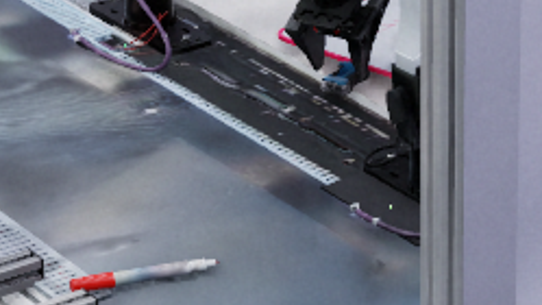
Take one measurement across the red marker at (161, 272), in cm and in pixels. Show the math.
Real size ~ 15.9 cm
Edge pixels: (69, 286), (215, 264)
Size in pixels = sqrt((215 - 69)**2 + (286 - 264)**2) = 148 px
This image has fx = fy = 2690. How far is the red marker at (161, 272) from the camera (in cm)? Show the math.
Depth = focal length * real size / size in pixels = 2690 * 15.9 / 148 = 289.0 cm
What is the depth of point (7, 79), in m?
3.295
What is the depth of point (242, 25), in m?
3.433
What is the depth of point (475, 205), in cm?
254.1
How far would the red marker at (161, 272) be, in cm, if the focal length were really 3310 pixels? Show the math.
Depth = focal length * real size / size in pixels = 3310 * 15.9 / 148 = 355.6 cm
